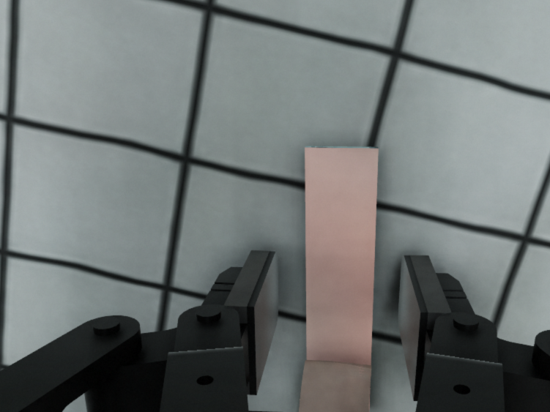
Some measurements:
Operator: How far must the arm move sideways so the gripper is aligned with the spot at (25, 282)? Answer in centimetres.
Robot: Around 8.9 centimetres left.
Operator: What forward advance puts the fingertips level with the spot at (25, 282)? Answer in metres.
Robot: 0.007 metres ahead.
